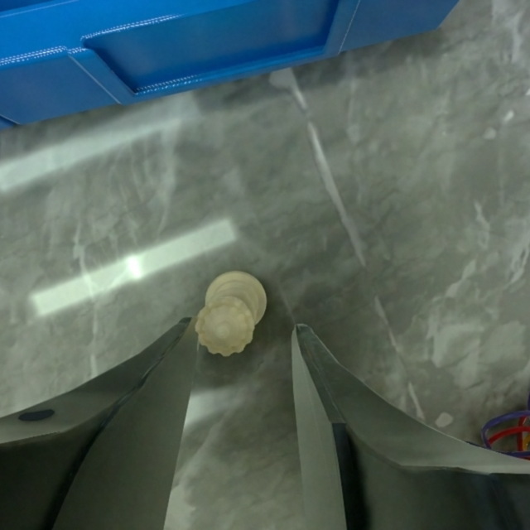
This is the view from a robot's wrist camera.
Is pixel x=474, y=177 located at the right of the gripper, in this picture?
yes

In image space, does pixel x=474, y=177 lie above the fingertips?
yes

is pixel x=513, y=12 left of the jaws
no

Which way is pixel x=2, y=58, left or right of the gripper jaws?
left

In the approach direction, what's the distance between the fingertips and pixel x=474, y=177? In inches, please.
around 2.2 inches

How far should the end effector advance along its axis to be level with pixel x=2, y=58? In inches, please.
around 1.0 inches

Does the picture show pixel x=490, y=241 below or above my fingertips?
above

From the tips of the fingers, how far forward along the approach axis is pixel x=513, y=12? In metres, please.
around 0.104 metres

